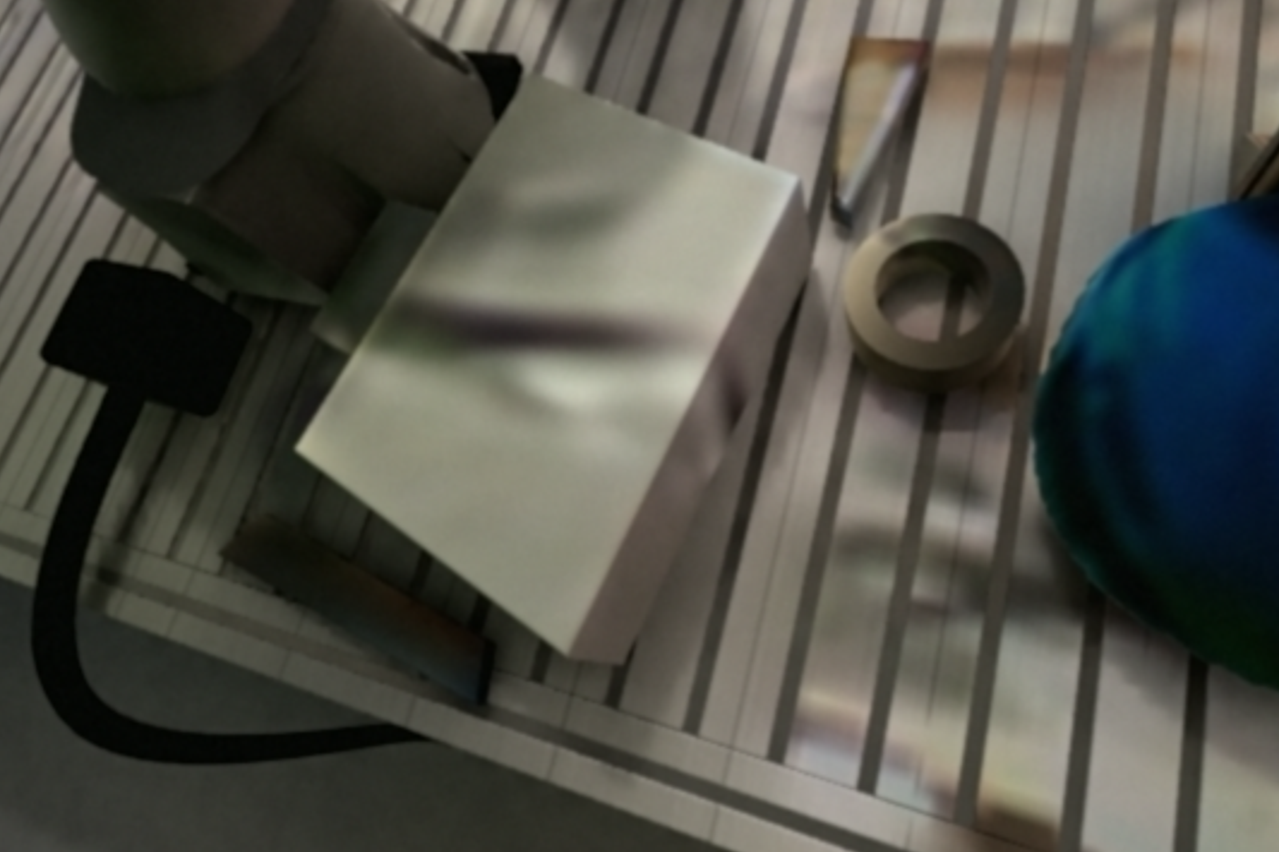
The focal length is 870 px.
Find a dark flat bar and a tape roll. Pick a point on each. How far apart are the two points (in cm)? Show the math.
Dark flat bar: at (406, 632), depth: about 49.8 cm
Tape roll: at (932, 246), depth: about 48.5 cm
Offset in the image plane: about 36.7 cm
Depth offset = 49.8 - 48.5 = 1.3 cm
Straight-line distance = sqrt(offset in the image plane^2 + depth offset^2) = sqrt(36.7^2 + 1.3^2) = 36.7 cm
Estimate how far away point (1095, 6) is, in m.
0.550
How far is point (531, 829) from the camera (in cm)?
115.9
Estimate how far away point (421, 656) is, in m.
0.491
